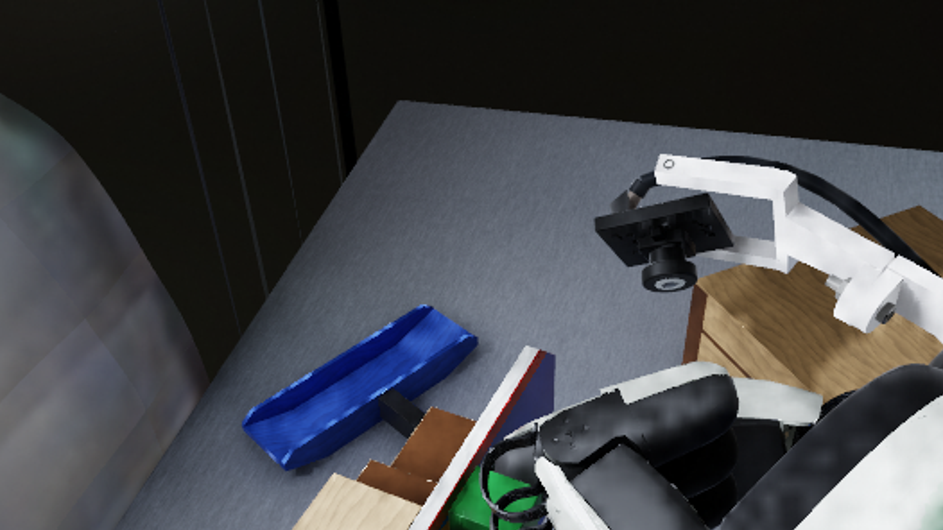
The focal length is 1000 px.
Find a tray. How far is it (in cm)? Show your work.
Location: (406, 366)
Opposite edges: (272, 458), (473, 334)
Size in the image = √((473 − 272)² + (458 − 334)²) = 236 px
Physical size ≈ 14.5 cm
Distance from the camera = focal length × physical size / size in the image = 1000 × 14.5 / 236 = 61.4 cm
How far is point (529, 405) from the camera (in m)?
0.378
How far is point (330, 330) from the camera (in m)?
0.661
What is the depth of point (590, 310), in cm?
65.2
